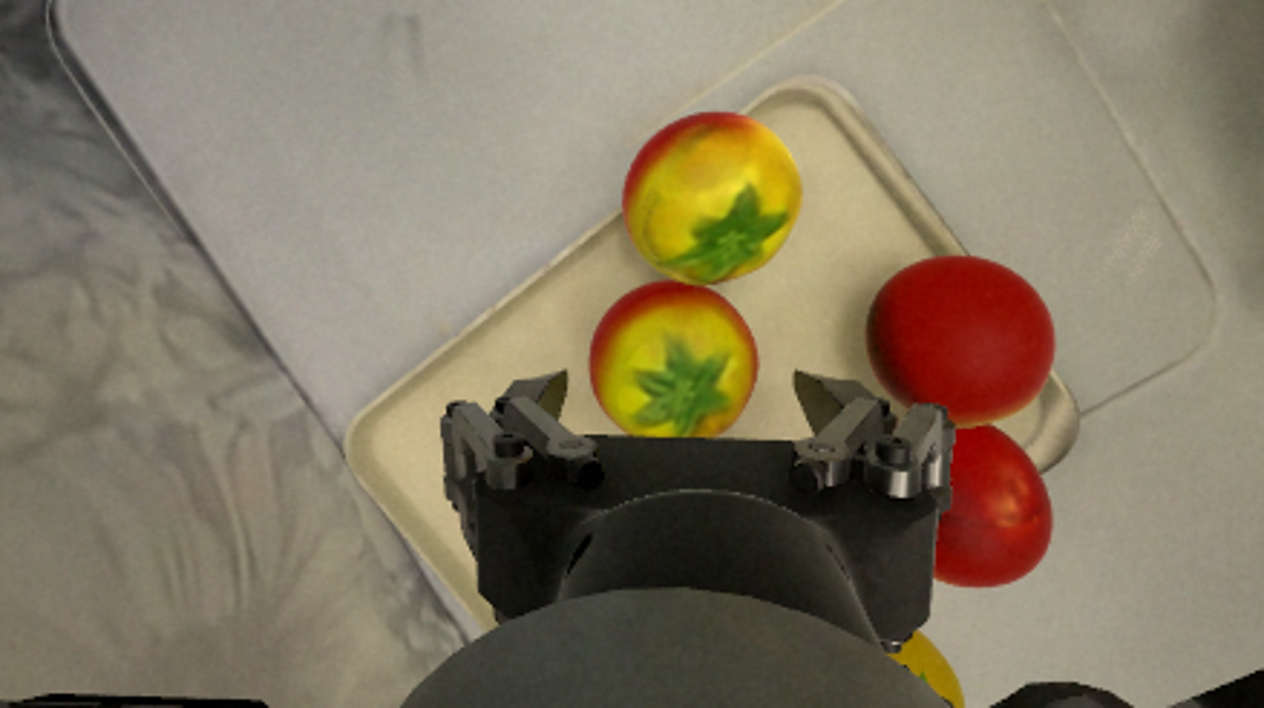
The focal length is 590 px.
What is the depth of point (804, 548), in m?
0.084
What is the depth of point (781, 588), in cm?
7.2
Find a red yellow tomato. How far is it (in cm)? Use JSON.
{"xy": [689, 389], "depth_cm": 23.6}
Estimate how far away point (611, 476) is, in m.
0.125
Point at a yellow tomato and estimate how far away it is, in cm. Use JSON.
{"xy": [715, 217], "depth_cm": 22.1}
